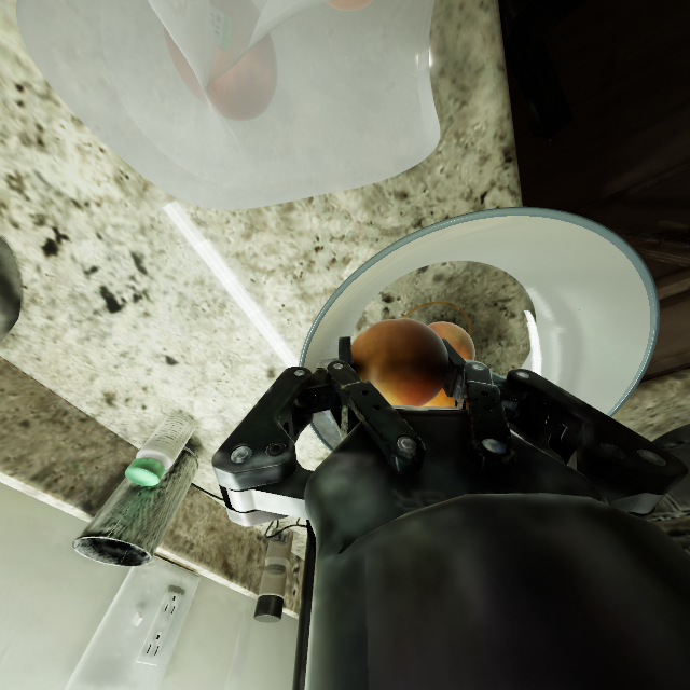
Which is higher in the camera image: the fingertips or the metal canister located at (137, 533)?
The fingertips.
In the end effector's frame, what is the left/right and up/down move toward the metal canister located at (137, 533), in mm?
Left by 278 mm, down by 254 mm.
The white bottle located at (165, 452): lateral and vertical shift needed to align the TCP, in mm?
Left by 271 mm, down by 198 mm.
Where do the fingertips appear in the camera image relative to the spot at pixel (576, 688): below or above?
Above.
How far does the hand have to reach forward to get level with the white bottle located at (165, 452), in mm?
About 87 mm.
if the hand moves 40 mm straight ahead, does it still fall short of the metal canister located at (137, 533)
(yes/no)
No.
